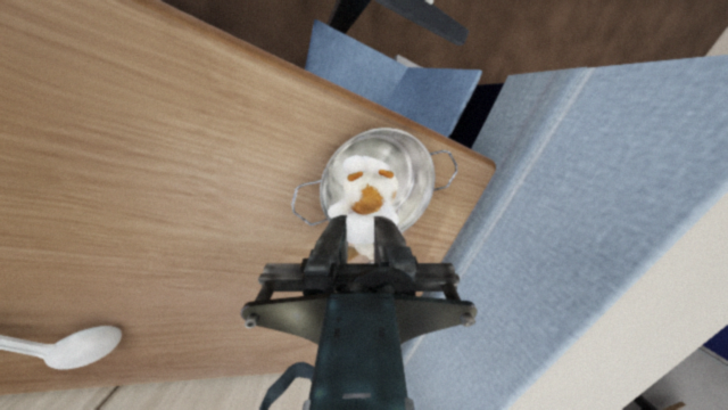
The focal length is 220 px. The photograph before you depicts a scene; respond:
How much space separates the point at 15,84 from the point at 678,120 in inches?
15.79

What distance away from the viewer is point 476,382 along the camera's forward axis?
225 mm

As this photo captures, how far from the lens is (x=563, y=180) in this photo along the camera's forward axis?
0.189 m

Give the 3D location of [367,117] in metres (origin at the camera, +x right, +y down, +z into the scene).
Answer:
(0.003, -0.074, 0.184)

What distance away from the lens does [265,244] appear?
208 mm

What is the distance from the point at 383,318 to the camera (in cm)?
8.0

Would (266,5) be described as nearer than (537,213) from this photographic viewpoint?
No

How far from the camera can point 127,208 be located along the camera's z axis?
165 millimetres

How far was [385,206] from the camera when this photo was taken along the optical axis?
0.452 ft

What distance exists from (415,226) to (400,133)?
0.118 meters

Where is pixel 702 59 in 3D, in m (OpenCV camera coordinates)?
(0.211, -0.090, 0.136)

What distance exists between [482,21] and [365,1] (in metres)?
0.783

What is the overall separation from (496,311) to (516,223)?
0.298ft

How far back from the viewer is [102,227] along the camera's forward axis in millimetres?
165

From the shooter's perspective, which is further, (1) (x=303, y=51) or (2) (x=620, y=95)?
(1) (x=303, y=51)

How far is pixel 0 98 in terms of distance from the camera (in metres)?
0.124

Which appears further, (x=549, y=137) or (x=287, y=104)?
(x=549, y=137)
